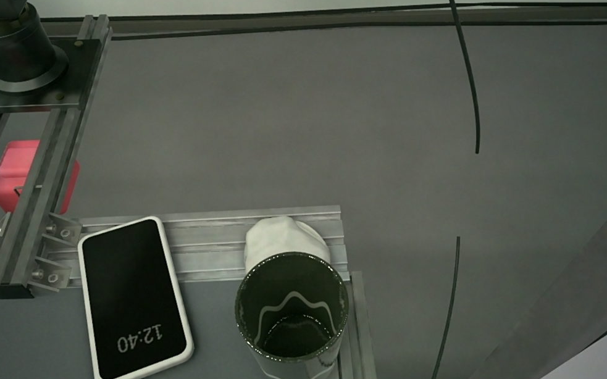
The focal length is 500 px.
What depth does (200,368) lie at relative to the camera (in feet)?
1.380

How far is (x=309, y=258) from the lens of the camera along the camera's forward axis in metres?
0.376

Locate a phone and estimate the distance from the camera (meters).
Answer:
[136,305], 0.443 meters

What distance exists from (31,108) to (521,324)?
60.8cm

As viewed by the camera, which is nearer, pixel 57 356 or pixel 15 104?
pixel 57 356

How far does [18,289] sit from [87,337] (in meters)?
0.077

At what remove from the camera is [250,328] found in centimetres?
38.4

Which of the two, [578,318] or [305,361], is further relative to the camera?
[305,361]

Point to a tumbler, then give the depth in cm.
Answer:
[295,295], 42.2 cm

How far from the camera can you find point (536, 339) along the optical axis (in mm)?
80

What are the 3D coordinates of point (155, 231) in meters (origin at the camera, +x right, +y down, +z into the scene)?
(-0.146, 0.042, 0.491)

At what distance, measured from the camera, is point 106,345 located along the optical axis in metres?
0.420

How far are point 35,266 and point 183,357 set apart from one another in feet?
0.565

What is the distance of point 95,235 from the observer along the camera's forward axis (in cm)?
48.7

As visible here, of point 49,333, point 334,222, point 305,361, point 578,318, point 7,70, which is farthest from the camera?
point 7,70

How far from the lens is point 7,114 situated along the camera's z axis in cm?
60.0

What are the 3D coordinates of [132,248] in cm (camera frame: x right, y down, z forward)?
(-16.5, 5.7, 47.9)

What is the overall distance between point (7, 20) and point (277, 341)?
439 millimetres

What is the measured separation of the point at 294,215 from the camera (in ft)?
1.711
